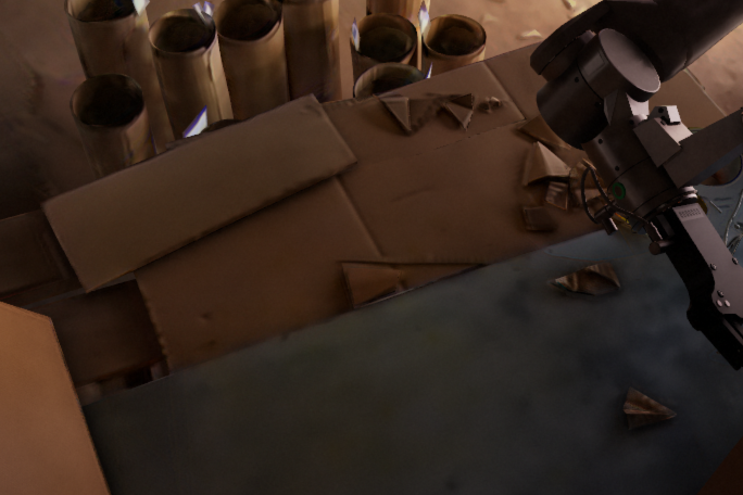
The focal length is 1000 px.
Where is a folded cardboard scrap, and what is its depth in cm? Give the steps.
Position in the image: (602, 277)
Opposite edges: (563, 288), (615, 274)
Apparent span = sqrt((615 - 563)^2 + (288 - 274)^2) = 54 px
Actual span ≈ 5.3 cm
Depth = focal length * actual span / apparent span = 1000 * 5.3 / 54 = 98.1 cm
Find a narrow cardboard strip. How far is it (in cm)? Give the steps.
Position in the image: (249, 154)
Opposite edges: (62, 248), (330, 120)
Apparent span = sqrt((330 - 62)^2 + (248 - 120)^2) = 297 px
Actual span ≈ 28.7 cm
Depth = focal length * actual span / apparent span = 1000 * 28.7 / 297 = 96.6 cm
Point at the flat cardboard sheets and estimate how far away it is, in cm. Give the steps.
Position in the image: (281, 271)
Opposite edges: (134, 276), (540, 139)
Apparent span = sqrt((540 - 134)^2 + (276 - 139)^2) = 428 px
Actual span ≈ 42.7 cm
Depth = focal length * actual span / apparent span = 1000 * 42.7 / 428 = 99.8 cm
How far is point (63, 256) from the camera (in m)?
0.965
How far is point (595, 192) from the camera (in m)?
1.030
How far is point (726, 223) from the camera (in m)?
0.946
